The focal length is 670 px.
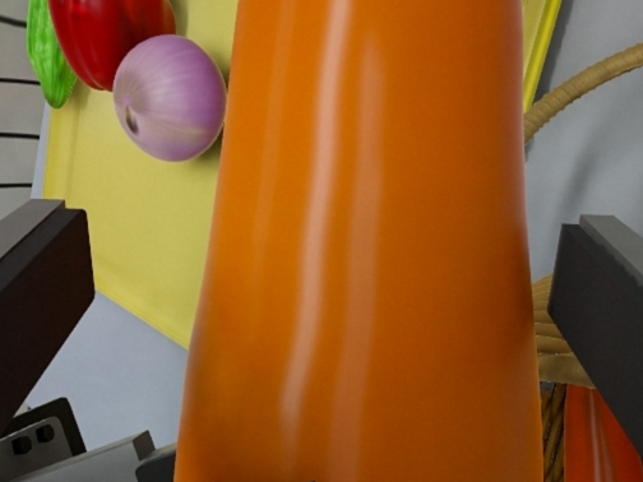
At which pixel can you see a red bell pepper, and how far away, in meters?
(103, 14), 0.431 meters

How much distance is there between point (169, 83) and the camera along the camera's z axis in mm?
407

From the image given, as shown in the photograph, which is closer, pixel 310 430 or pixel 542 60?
pixel 310 430

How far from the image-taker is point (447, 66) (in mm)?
68

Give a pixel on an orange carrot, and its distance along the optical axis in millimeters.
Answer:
[308, 297], 68 millimeters

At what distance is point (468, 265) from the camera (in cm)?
7.0

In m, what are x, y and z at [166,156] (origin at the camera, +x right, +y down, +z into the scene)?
(-0.101, -0.055, 0.436)

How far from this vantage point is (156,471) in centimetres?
11.9

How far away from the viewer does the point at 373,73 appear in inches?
2.65

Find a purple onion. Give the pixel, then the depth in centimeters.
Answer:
[157,73], 40.9 centimeters

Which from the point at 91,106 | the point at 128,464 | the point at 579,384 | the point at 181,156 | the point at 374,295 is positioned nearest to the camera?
the point at 374,295

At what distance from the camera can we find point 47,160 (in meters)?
0.584

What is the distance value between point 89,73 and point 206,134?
104 millimetres

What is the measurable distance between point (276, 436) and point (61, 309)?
0.028 meters

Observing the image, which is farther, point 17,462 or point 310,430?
point 17,462

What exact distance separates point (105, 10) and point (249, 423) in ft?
1.374

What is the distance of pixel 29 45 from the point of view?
20.74 inches

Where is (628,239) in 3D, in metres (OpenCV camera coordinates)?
(0.035, 0.000, 0.075)

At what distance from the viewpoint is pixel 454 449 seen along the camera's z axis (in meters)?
0.068

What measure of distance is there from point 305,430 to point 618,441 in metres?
0.253
